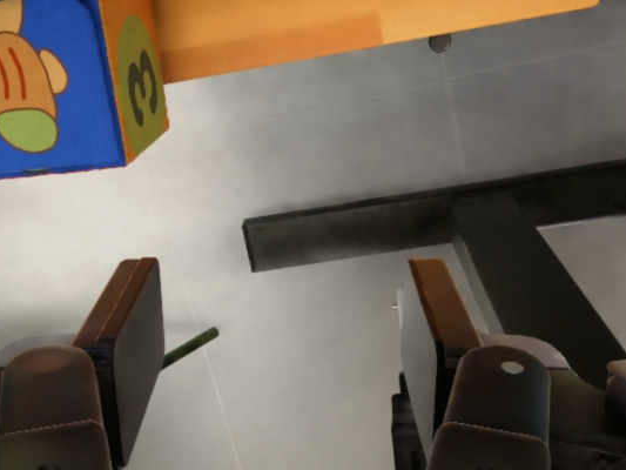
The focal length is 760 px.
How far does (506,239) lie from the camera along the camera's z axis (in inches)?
32.94

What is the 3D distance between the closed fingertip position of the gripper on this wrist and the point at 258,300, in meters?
0.93

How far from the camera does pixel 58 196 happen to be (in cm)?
102.3

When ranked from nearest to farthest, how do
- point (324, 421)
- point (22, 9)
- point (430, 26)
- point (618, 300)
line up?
point (22, 9) < point (430, 26) < point (618, 300) < point (324, 421)

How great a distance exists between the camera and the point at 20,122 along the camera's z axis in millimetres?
316

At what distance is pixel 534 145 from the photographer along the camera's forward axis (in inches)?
38.56

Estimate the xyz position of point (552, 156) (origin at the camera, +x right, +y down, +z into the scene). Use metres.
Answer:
(0.306, -0.100, 0.984)

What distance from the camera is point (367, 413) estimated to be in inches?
44.49

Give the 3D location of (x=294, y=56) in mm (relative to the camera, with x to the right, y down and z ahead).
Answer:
(-9, -89, 384)

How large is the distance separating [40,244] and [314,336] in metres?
0.40

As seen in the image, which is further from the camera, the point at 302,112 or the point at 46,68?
the point at 302,112

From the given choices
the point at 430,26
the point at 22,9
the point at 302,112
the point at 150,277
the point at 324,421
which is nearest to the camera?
the point at 150,277

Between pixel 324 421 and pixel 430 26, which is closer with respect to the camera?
pixel 430 26

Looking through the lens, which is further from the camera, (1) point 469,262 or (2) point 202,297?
(2) point 202,297

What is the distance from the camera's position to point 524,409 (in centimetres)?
9.1

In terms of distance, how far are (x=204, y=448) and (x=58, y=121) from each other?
92.6cm

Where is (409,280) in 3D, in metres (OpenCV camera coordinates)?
(0.017, 0.008, 0.139)

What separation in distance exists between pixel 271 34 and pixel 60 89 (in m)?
0.12

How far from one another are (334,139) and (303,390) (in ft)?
1.24

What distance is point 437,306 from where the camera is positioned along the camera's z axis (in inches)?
4.83

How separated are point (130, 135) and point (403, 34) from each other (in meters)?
0.14

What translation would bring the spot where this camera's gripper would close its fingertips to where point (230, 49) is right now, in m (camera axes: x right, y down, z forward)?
(-0.035, -0.107, 0.233)

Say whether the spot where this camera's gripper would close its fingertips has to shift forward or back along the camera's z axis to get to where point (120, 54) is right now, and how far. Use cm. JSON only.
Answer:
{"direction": "forward", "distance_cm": 17.3}

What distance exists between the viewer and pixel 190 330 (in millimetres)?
1090

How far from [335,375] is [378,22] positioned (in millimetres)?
794

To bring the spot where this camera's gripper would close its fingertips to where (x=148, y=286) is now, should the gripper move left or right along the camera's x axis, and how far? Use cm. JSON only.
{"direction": "left", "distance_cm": 2.3}

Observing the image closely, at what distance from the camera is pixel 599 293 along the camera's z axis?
1.05 meters
